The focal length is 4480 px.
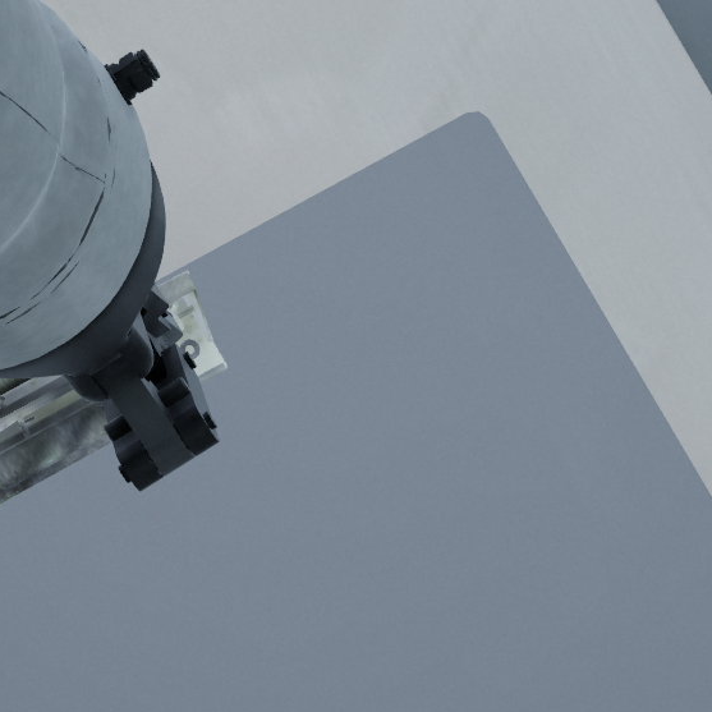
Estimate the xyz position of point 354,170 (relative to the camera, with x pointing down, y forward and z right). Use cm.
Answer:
(-6.1, 146.7, 0.0)

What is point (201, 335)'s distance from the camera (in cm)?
126.0

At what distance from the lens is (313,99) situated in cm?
148.1

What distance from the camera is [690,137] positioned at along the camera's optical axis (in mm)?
1475

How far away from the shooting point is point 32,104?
0.96 meters

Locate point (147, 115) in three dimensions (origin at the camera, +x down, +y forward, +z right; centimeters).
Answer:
(-7.9, 147.7, -6.9)

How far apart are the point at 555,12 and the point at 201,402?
0.38 m

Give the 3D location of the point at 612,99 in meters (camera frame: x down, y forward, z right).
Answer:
(-0.085, 1.483, 0.085)

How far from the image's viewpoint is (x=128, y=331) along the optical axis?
1.11m

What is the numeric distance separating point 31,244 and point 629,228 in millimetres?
480

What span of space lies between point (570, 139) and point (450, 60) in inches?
1.97

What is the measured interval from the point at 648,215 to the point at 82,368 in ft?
1.25

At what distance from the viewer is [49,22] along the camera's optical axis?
101.9 cm

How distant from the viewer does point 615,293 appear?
144.4 centimetres

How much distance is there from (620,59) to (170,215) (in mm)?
161

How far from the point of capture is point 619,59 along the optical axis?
58.70 inches

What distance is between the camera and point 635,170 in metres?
1.47

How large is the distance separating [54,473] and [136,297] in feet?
0.49
